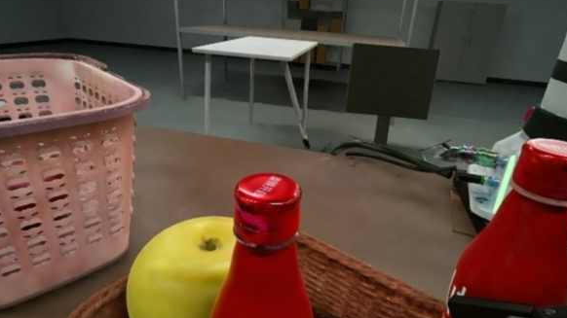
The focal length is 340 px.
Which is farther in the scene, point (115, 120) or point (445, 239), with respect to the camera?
point (445, 239)

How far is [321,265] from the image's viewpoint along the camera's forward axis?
11.94 inches

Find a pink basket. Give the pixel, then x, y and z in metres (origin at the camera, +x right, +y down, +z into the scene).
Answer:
(13, 275), at (-0.227, 0.098, 0.292)

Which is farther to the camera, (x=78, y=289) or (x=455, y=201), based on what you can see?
(x=455, y=201)

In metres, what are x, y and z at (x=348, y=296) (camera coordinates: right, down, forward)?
(0.056, 0.118, 0.289)

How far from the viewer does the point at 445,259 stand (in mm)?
394

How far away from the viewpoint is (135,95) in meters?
0.314

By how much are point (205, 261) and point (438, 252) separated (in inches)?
12.08

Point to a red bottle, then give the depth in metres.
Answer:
(538, 272), 0.150 metres

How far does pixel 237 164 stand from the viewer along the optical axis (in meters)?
0.601

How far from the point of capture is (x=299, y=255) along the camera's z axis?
1.040ft

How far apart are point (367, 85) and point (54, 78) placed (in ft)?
3.968

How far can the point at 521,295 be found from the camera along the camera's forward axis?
0.501 feet

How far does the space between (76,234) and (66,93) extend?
0.243m

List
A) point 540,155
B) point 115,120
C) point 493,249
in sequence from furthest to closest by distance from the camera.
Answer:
1. point 115,120
2. point 493,249
3. point 540,155

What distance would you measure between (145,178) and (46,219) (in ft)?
0.832

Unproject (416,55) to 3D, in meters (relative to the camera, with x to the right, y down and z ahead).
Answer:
(0.538, -0.417, 1.358)

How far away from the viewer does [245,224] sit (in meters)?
0.133

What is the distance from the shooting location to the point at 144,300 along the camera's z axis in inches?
7.91
